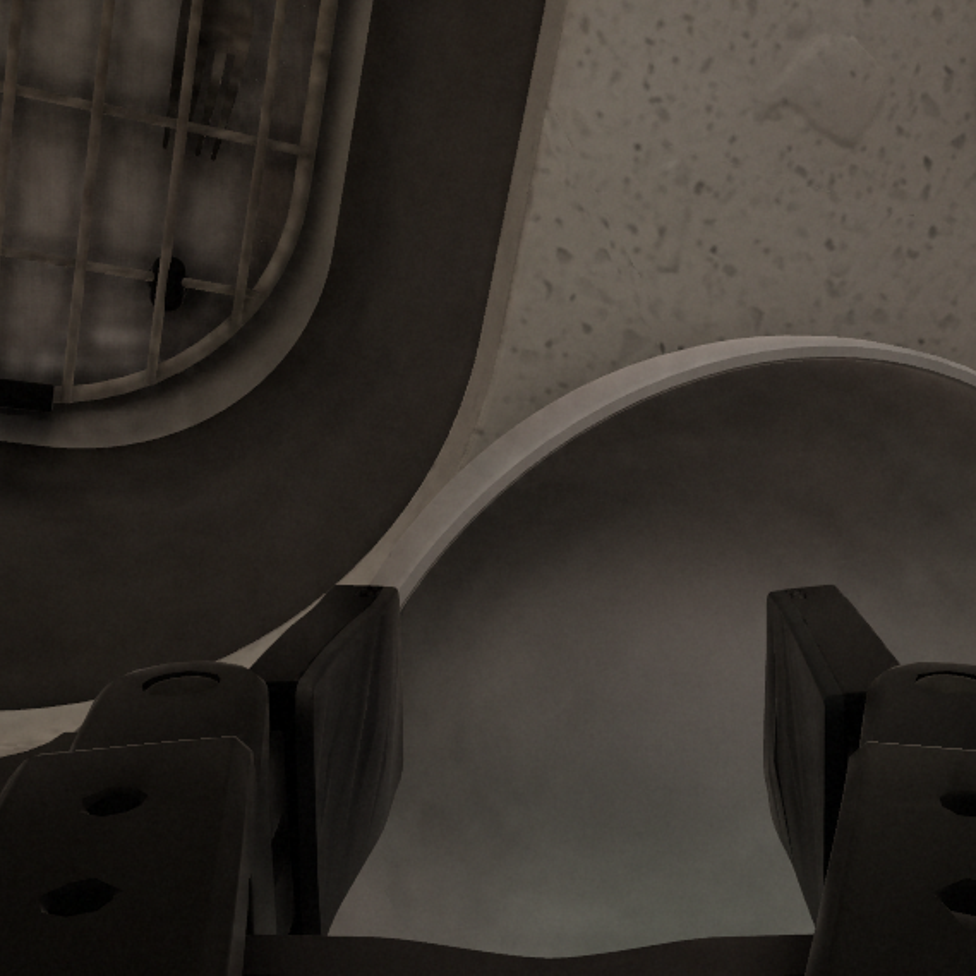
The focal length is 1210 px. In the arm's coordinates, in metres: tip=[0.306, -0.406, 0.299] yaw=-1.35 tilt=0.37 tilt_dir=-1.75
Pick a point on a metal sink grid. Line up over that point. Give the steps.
Metal sink grid: at (18, 395)
Spot straight below the gripper: (290, 281)
Gap right in the image ≈ -0.097 m
Gap up in the image ≈ -0.035 m
Image right, in the arm's axes = (cos(yaw), sin(yaw)) = (cos(-1.35), sin(-1.35)) = (0.219, -0.976)
Image up, in the arm's axes = (-sin(yaw), cos(yaw)) = (0.976, 0.219)
Move = gap right × image right + gap up × image up = -0.097 × (0.219, -0.976) + (-0.035) × (0.976, 0.219) = (-0.055, 0.087) m
Target = tip + move = (0.306, -0.406) + (-0.055, 0.087) = (0.251, -0.319) m
Length of the move = √((-0.055)² + 0.087²) = 0.103 m
Lined up before moving (within 0.02 m)? 0.103 ≥ 0.02, so no
